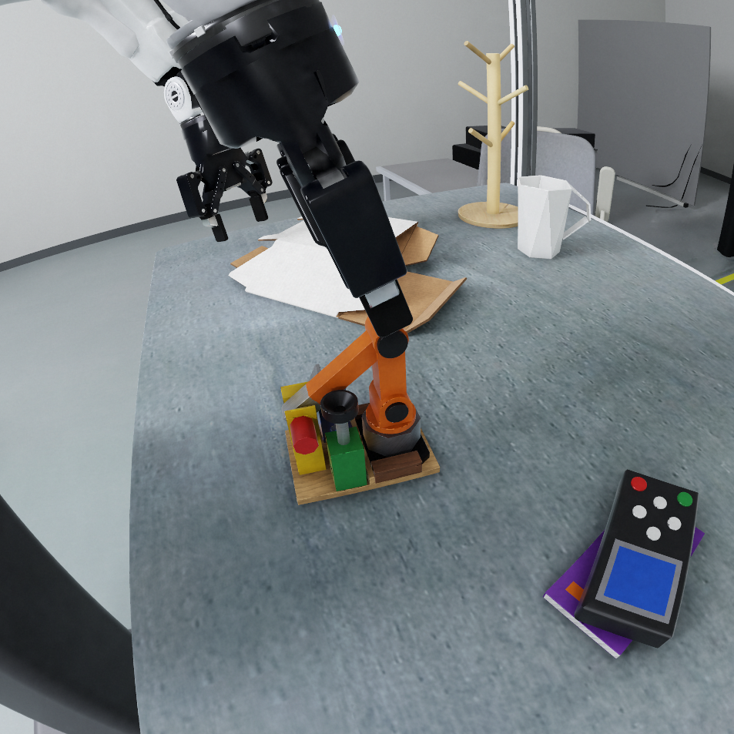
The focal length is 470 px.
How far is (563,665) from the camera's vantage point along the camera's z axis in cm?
20.9

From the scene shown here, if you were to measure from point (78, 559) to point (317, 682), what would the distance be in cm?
137.9

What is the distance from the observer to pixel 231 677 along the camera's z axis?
215 mm

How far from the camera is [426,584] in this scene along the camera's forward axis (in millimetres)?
262

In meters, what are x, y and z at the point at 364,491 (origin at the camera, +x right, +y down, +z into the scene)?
(-0.001, 0.089, 0.323)

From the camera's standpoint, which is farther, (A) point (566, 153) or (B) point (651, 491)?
(A) point (566, 153)

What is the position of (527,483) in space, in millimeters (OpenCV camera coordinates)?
(116, 85, 317)

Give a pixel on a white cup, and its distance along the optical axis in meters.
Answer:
(541, 203), 0.550 meters

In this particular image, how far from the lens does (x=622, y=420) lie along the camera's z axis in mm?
354

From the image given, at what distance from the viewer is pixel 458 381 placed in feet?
1.355

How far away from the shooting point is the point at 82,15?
1.263ft

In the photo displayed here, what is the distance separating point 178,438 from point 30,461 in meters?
1.681

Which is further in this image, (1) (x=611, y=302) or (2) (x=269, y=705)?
(1) (x=611, y=302)

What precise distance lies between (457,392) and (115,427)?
1.694 m

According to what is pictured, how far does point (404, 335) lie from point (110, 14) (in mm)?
543

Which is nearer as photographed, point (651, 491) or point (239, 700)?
point (239, 700)

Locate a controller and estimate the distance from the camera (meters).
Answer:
(621, 573), 0.224 meters

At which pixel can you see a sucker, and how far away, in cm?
(348, 475), 30.9 cm

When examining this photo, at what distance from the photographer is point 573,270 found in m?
0.574

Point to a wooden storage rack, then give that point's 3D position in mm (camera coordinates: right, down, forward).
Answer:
(487, 212), at (207, -258, 743)

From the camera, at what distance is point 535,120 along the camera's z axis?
0.822m
